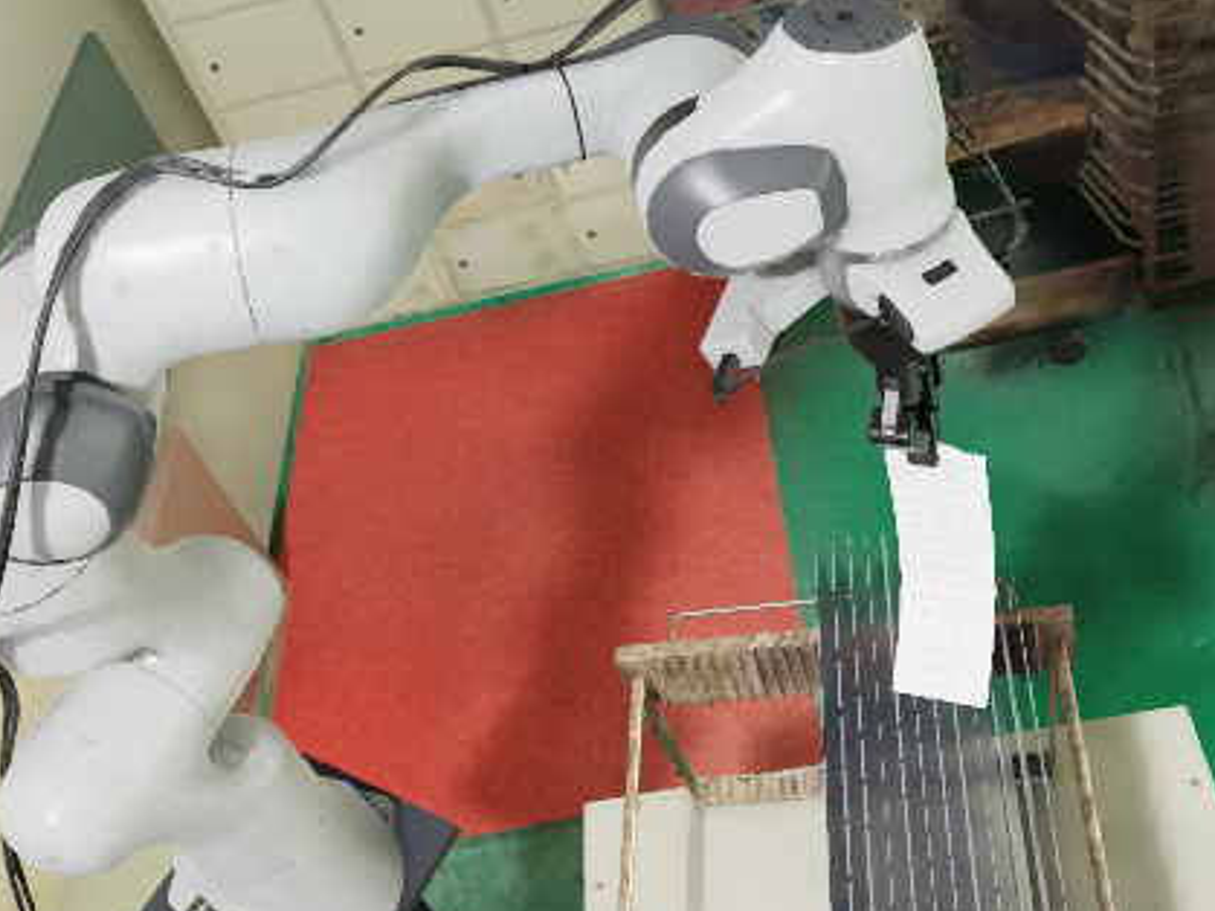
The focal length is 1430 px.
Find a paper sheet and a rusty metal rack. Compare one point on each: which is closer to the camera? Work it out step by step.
Paper sheet: at (940, 564), depth ~ 104.9 cm
Rusty metal rack: at (798, 665), depth ~ 131.7 cm
Compare the depths: 104.9 < 131.7
Closer: paper sheet
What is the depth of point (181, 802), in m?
0.999
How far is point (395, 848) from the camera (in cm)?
126.1
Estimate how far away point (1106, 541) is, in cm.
249.2
